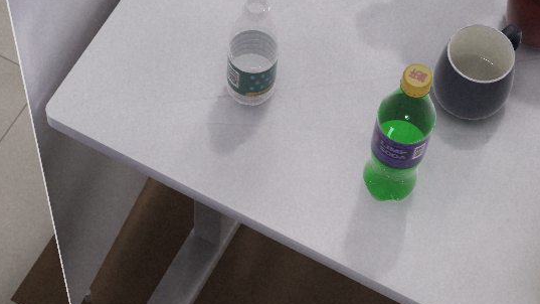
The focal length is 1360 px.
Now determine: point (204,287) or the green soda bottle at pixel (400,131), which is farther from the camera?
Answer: Point (204,287)
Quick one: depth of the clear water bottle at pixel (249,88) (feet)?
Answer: Approx. 5.2 ft
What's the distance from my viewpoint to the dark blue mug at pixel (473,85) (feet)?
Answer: Approx. 5.1 ft
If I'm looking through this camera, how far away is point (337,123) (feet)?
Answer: Approx. 5.3 ft
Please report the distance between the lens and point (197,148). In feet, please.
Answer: Approx. 5.2 ft
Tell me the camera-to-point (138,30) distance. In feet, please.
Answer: Approx. 5.5 ft
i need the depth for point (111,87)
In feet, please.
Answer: Approx. 5.3 ft
